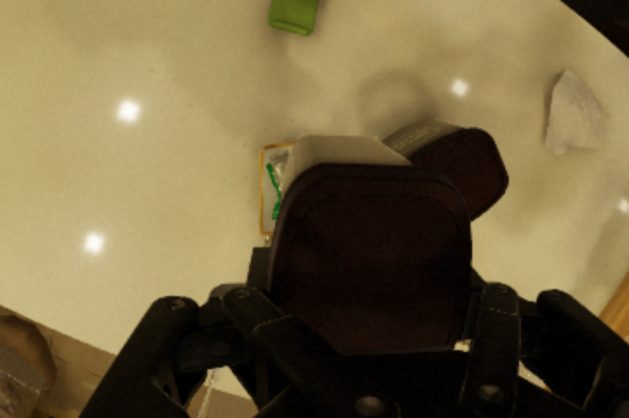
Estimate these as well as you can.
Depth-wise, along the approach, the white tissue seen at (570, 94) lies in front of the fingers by twenty-two centimetres.
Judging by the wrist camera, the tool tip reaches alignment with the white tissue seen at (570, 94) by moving up.
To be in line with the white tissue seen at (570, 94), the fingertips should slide twenty-seven centimetres to the right.
